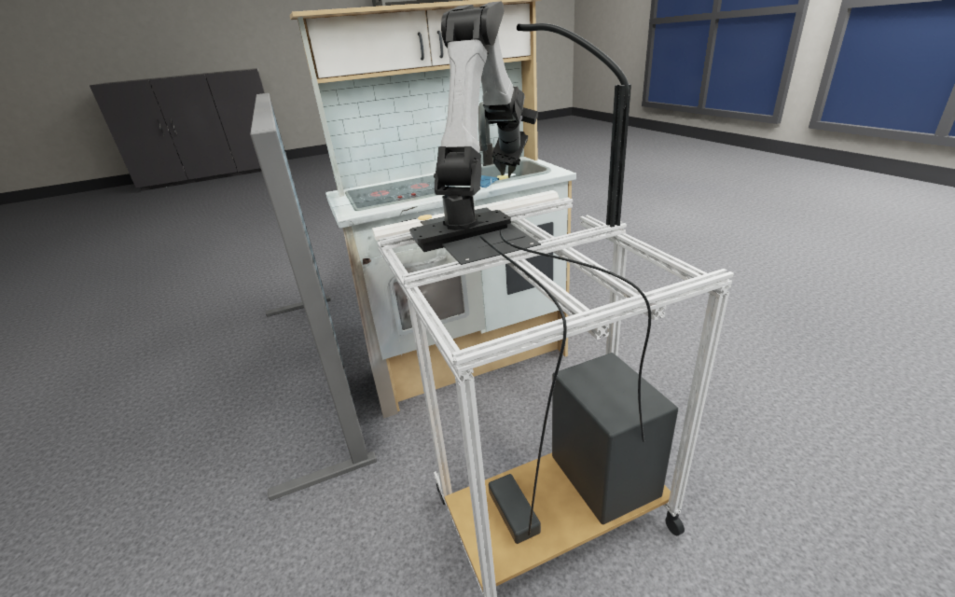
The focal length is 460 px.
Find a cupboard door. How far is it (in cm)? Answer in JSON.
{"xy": [383, 48], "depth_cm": 115.4}
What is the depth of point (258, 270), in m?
2.448
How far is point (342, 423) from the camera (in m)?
1.163
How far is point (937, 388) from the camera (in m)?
1.331
